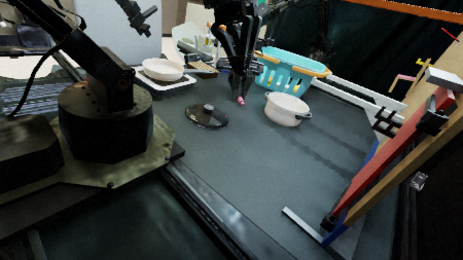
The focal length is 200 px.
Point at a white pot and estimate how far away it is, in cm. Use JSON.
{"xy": [280, 114], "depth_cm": 54.1}
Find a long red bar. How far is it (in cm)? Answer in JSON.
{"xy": [394, 151], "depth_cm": 21.8}
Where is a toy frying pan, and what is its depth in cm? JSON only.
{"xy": [153, 66], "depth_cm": 60.1}
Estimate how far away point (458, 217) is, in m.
0.271
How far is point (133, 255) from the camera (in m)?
0.229
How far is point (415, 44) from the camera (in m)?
0.784
